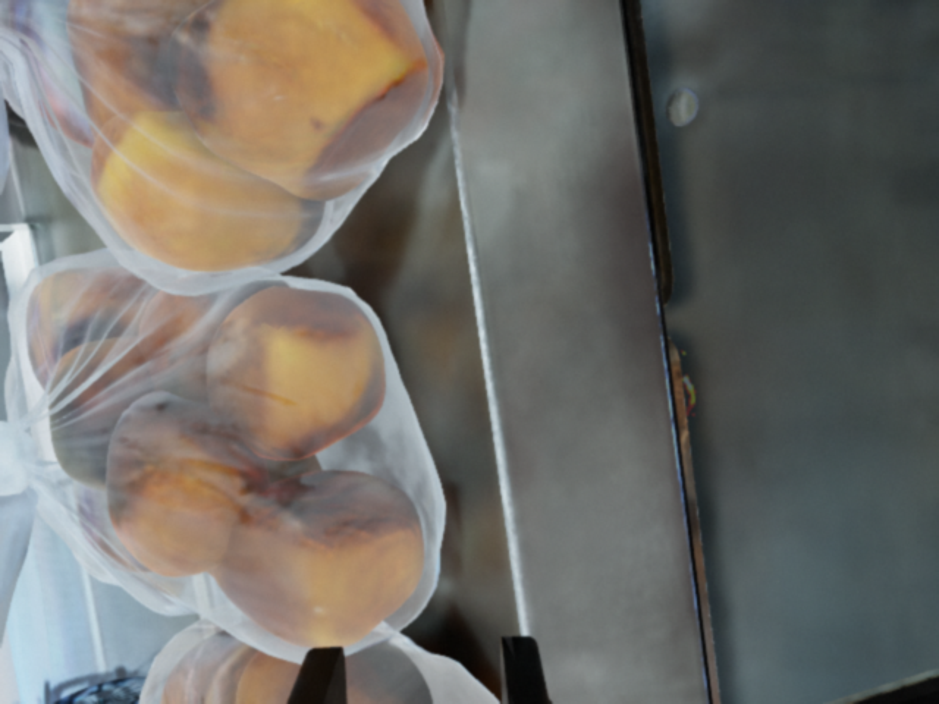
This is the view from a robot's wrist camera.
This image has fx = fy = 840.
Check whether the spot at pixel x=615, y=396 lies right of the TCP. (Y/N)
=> Y
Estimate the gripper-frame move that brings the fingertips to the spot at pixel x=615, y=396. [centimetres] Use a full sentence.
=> The fingertips will meet the spot at pixel x=615, y=396 after a gripper-frame move of 5.2 centimetres right, 4.3 centimetres up and 8.7 centimetres forward.
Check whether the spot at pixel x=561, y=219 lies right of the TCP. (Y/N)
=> Y
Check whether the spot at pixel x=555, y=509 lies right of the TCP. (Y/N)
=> Y
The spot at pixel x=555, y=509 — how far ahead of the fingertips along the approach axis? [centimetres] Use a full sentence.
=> Along the tool axis, the spot at pixel x=555, y=509 sits beyond the tool tip by 7.7 centimetres.
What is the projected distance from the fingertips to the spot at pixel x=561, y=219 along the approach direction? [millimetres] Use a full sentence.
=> In the pointing direction, the distance still to close between the jaws and the spot at pixel x=561, y=219 is 85 millimetres.
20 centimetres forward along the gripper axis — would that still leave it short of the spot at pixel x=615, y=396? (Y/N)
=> N
